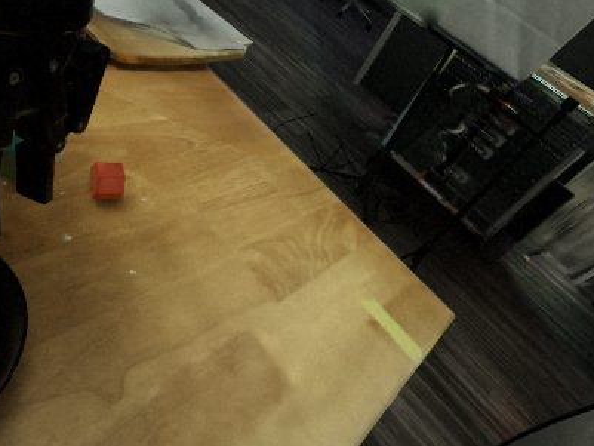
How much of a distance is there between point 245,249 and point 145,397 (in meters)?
0.194

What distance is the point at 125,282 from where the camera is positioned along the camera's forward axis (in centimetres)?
40.0

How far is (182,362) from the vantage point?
0.377 meters

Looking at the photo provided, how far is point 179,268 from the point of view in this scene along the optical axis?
0.437 meters

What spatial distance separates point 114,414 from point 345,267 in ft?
1.037

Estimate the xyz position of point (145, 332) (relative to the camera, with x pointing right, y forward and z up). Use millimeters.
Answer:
(-134, 378, -94)

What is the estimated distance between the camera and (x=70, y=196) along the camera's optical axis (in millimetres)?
432

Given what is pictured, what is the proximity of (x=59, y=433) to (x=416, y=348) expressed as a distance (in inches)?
14.76

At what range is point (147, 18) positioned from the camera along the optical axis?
2.286 feet

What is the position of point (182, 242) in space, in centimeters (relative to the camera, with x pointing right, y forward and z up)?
(-12.6, 46.1, -1.8)

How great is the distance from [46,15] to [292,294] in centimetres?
37.3

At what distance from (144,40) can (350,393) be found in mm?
593

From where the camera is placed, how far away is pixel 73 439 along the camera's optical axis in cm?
30.6

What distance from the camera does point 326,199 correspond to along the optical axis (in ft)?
2.095

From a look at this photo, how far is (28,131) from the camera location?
243 millimetres

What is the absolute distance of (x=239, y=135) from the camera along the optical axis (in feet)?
2.117

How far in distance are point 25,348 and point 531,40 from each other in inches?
44.40

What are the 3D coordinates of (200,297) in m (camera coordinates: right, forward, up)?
(-0.098, 0.427, -0.071)
